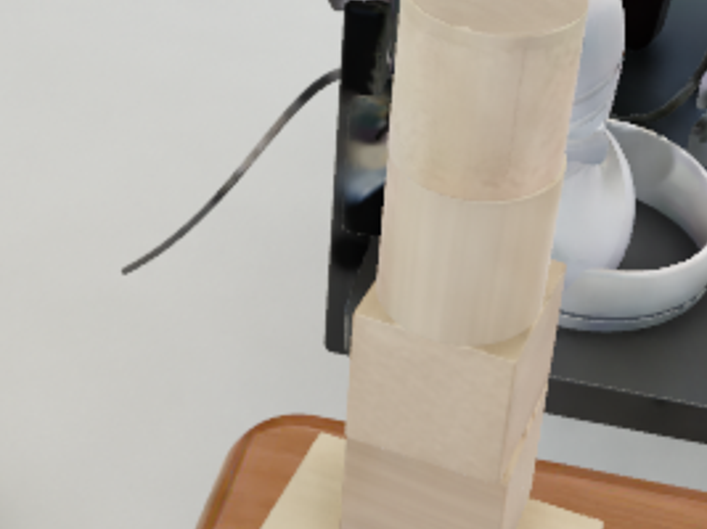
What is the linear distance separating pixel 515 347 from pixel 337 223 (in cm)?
29.9

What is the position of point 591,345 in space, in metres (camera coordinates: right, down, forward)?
(0.080, 0.027, 0.511)

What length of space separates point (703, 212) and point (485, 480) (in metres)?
0.304

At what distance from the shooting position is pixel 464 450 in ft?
0.877

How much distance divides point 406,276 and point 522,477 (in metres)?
0.060

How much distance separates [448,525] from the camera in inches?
11.07

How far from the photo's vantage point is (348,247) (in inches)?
21.89

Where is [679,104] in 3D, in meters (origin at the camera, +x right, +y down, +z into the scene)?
(0.137, -0.067, 0.631)

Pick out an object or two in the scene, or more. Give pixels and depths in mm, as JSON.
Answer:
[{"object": "wooden cylinder", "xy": [472, 75], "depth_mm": 220}, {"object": "wooden block", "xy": [417, 387], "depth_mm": 263}]

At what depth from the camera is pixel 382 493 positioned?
0.283 m

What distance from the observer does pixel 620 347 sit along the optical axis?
0.510 meters

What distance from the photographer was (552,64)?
0.728 feet

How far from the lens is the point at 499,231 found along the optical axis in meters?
0.239

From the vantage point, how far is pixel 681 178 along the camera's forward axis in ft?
1.832
